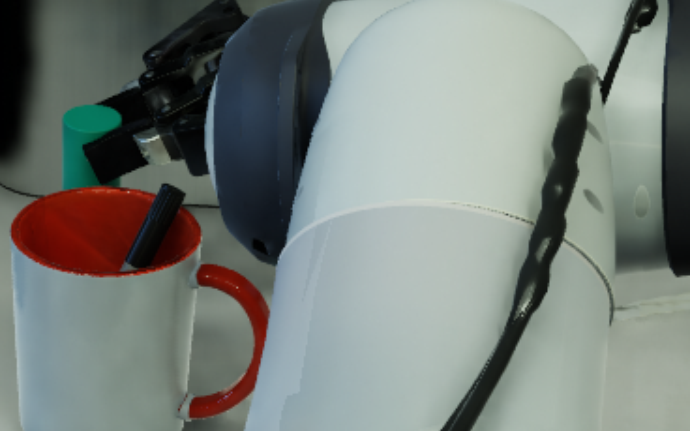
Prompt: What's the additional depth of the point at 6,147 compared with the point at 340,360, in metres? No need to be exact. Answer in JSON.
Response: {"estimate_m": 0.8}

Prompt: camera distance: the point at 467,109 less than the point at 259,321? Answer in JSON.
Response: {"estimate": true}

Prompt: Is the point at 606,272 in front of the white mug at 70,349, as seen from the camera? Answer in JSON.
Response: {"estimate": true}

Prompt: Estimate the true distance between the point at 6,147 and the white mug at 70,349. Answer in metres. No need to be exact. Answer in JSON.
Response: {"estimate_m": 0.3}

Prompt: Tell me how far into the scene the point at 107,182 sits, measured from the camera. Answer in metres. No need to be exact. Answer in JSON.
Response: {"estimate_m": 1.7}

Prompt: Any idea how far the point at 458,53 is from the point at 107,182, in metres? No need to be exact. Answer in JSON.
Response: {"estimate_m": 0.6}

